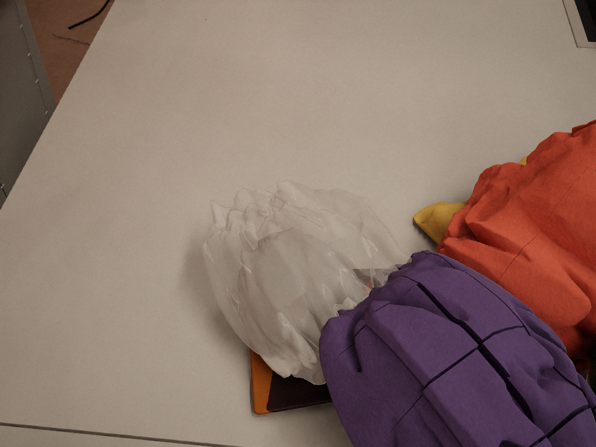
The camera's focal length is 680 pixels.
The camera is separated from the crumpled translucent packaging located at 322,255 by 45 cm.
The range offset of pixel 46,333 beyond pixel 531,337 is 12 cm.
Out of pixel 297,27 and pixel 519,431, closest to the camera is pixel 519,431.
As the crow flies, pixel 293,364 to pixel 166,421 is 9 cm.
In the real scene, pixel 519,431 and the crumpled translucent packaging located at 322,255 are separated by 16 cm, point to point.
The straight-line distance between pixel 562,322 and pixel 46,333 is 36 cm.
